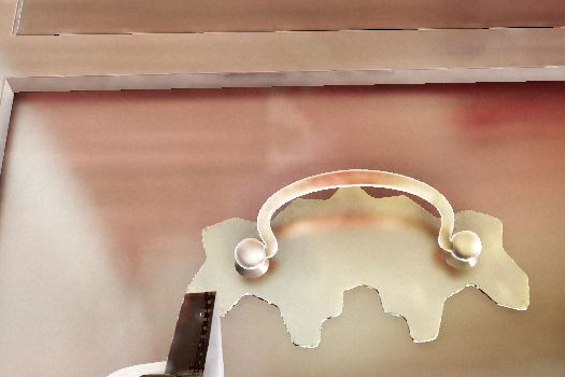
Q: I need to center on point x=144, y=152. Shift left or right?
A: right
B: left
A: B: left
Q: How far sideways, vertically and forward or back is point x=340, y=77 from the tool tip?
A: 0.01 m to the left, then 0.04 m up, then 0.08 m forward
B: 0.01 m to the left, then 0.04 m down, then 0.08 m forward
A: A: 0.01 m to the left, then 0.04 m up, then 0.08 m forward
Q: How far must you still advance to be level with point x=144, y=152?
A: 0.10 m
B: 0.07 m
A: B: 0.07 m
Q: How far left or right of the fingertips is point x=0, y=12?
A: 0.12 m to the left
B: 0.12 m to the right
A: A: 0.12 m to the left
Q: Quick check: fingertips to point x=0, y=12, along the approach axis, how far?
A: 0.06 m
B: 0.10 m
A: B: 0.10 m
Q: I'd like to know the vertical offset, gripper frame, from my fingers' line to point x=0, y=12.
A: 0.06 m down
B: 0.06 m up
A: B: 0.06 m up
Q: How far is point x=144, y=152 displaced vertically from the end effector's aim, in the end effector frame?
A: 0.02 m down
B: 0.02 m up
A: B: 0.02 m up
